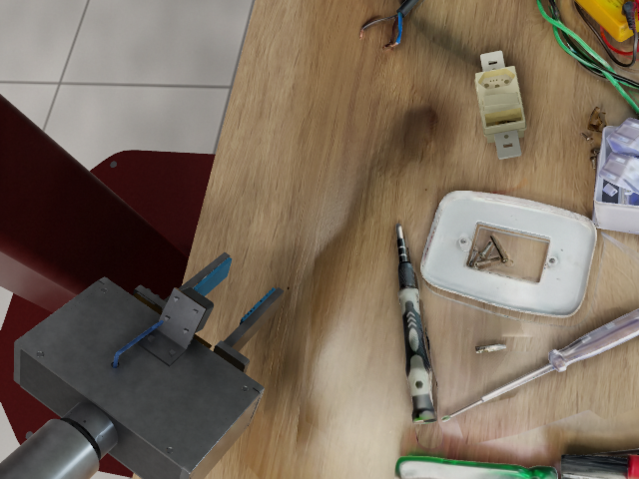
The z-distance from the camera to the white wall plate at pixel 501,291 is 0.60 meters.
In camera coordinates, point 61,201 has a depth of 0.83 meters.
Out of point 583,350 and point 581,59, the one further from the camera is point 581,59.
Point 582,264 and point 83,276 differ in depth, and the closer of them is point 582,264.
